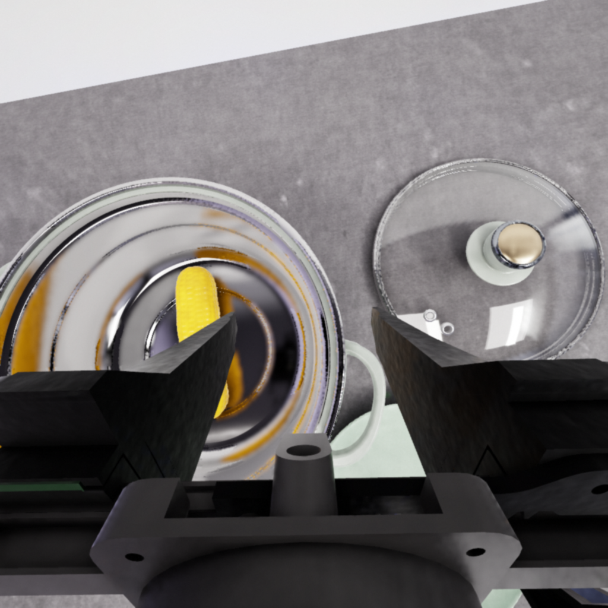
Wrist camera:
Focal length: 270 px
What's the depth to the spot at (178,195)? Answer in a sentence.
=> The spot at (178,195) sits 18.8 cm from the camera.
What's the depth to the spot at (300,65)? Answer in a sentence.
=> The spot at (300,65) sits 34.8 cm from the camera.
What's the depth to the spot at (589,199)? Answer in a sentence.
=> The spot at (589,199) sits 30.3 cm from the camera.
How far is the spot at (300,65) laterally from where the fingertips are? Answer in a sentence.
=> With respect to the gripper tips, the lateral displacement of the spot at (300,65) is 0.4 cm left.
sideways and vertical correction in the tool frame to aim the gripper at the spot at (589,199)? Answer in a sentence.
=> The alignment correction needed for the spot at (589,199) in gripper coordinates is 31.8 cm right and 3.2 cm up.
